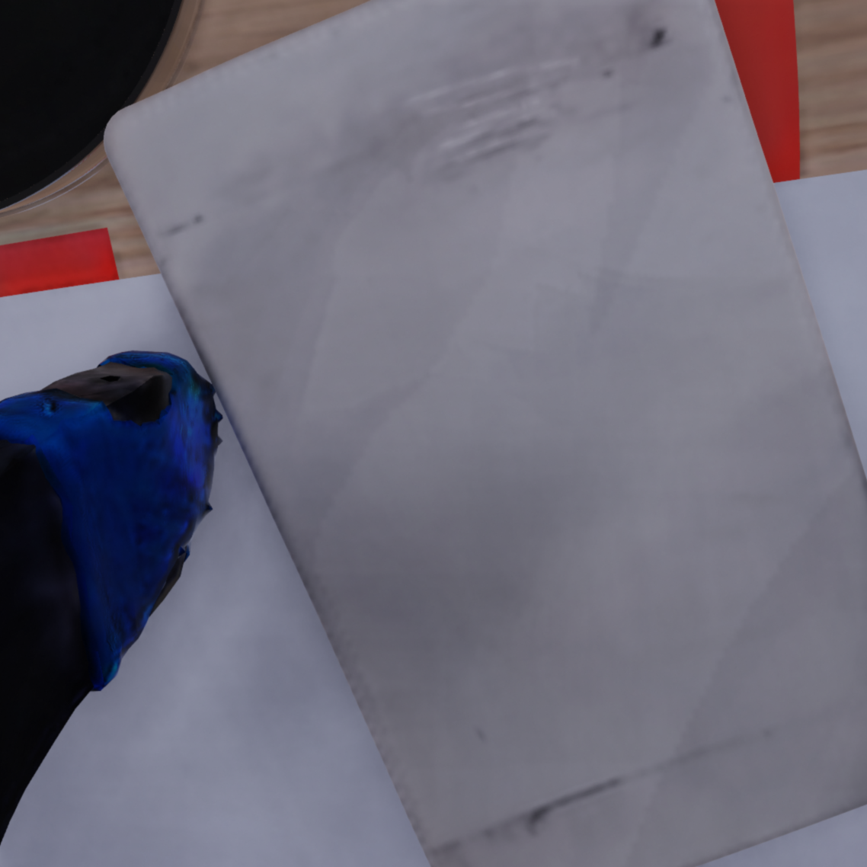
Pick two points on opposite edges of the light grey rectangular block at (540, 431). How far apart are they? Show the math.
Actual size ≈ 6.1 cm
Edges: (278, 528), (819, 328)
Size in pixels = √((819 − 278)² + (528 − 328)²) = 577 px
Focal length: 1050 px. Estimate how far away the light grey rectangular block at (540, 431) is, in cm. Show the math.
Distance = focal length × actual size ÷ size in pixels = 1050 × 6.1 ÷ 577 = 11.1 cm
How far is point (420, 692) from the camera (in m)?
0.117
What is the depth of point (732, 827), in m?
0.121
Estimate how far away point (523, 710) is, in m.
0.118
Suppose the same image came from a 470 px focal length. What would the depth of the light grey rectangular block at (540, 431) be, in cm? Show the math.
Distance = focal length × actual size ÷ size in pixels = 470 × 6.1 ÷ 577 = 5.0 cm
